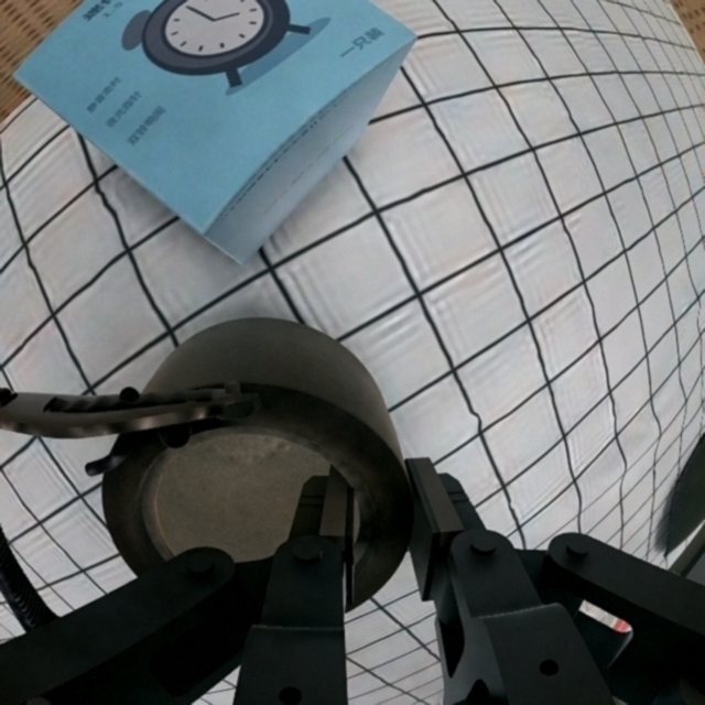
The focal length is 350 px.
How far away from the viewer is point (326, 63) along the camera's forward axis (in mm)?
57

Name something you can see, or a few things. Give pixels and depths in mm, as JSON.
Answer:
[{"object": "blue box", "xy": [237, 91], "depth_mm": 55}]

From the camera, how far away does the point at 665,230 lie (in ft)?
0.566

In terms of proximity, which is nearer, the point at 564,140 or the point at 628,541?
the point at 564,140

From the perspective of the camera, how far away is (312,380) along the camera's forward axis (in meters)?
0.076

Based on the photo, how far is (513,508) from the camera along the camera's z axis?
6.78 inches

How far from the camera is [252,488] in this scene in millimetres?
125

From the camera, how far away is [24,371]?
114 millimetres

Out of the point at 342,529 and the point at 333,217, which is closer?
the point at 342,529

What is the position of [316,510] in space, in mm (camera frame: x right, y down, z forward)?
(-8, 37, 76)

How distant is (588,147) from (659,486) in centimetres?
29.3

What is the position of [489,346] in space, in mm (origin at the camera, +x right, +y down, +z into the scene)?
(64, -3, 155)

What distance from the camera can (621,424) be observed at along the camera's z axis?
18.8 cm

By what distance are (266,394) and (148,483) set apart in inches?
1.55

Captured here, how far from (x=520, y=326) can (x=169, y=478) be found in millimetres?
169

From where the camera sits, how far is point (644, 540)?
9.29 inches

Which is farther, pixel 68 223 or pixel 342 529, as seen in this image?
pixel 68 223

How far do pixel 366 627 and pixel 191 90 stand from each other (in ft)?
0.858
